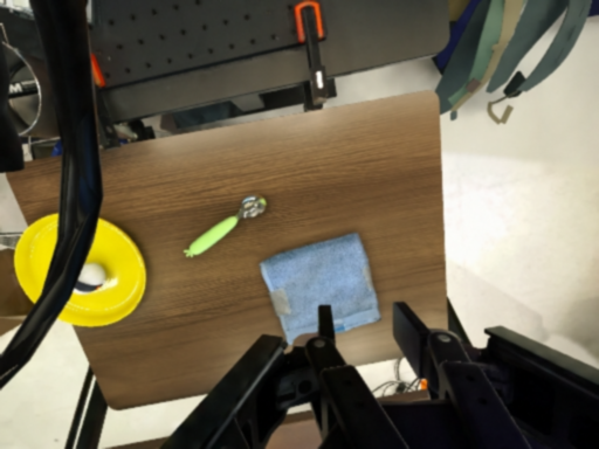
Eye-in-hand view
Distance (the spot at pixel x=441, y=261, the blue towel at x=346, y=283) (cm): 16
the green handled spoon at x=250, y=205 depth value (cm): 43
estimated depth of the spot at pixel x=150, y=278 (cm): 45
